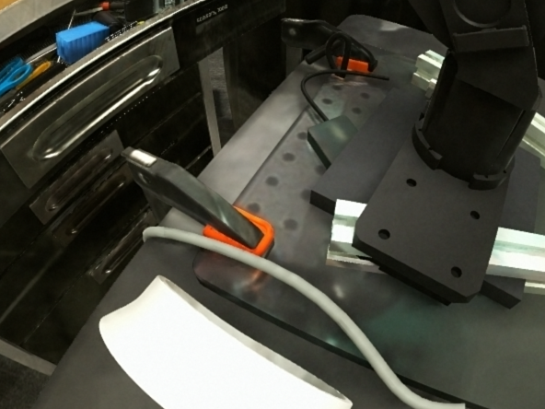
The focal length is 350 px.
Question: Range to point (286, 379) (cm)?
Answer: 8.2

Question: What distance is point (390, 99) from the camera at (cm)?
Answer: 26.2

Question: Let me check the distance from point (493, 123) to point (286, 379). I need it in cm.
Answer: 15.0

Question: please estimate depth for point (144, 85)
I need it in cm.
Answer: 32.4

Question: Is the camera more than 23 cm away from point (128, 311)? Write 1 for yes and 0 for no.
Answer: 0

